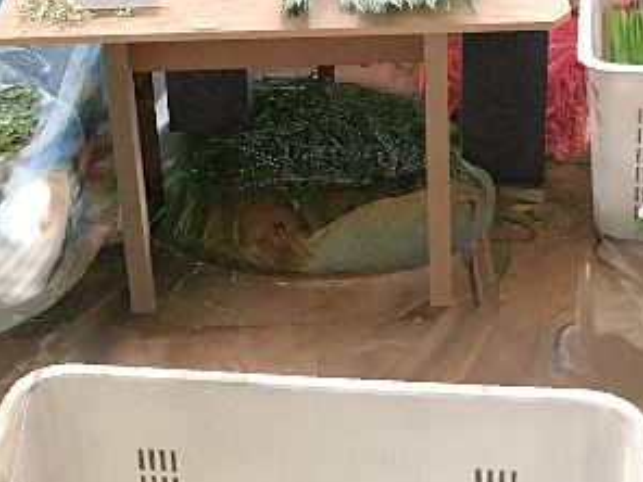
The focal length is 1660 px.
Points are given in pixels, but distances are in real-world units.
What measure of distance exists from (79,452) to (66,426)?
3.9 cm

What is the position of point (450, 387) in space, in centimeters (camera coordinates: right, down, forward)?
(13.6, 15.5, 180.2)

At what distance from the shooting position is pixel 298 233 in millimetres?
2649

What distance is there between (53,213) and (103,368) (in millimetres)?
716

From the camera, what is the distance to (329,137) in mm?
2804

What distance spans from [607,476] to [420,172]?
1.016 m

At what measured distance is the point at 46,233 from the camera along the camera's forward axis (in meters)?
2.512

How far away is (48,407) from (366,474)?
1.176ft

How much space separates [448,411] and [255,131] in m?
1.104

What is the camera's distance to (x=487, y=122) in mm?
2836

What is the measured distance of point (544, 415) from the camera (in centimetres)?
178.8

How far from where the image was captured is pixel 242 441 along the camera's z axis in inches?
73.01

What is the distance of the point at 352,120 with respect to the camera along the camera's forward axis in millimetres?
2857

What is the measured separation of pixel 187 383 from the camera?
1828 millimetres

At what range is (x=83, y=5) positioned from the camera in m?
2.359

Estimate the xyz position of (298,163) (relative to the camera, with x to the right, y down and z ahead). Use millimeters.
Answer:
(-38, -127, 2742)

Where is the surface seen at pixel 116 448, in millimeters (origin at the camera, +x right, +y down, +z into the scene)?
(-232, 235, 1881)

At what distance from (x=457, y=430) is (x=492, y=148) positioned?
3.676 ft
